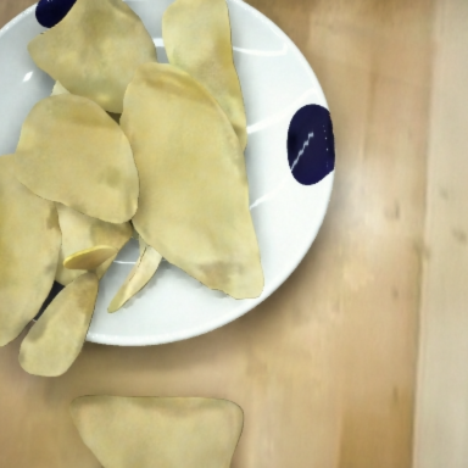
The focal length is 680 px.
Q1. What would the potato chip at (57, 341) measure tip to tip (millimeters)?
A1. 37 mm.

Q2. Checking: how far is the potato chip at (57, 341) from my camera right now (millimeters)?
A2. 217 mm.

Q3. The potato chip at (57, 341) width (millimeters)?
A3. 17 mm.

